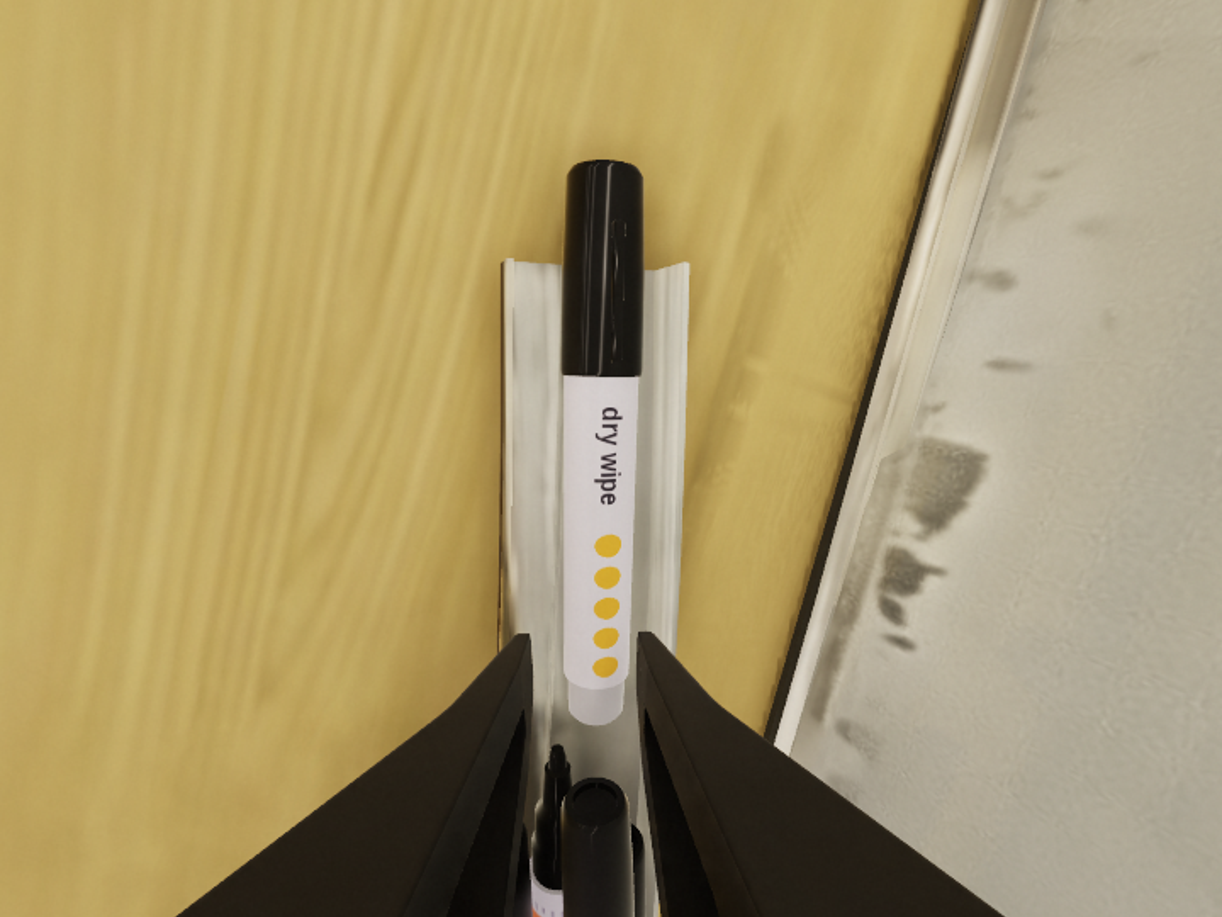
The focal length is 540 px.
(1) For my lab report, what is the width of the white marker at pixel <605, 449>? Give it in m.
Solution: It's about 0.016 metres across.
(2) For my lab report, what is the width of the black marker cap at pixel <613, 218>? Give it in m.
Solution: It's about 0.017 metres across.
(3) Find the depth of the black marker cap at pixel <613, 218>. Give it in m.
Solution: The black marker cap at pixel <613, 218> sits about 0.106 metres away.
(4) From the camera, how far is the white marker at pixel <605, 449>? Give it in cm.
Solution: 11.7 centimetres.
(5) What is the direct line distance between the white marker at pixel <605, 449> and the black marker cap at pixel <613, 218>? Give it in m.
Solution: Around 0.046 metres, point to point.
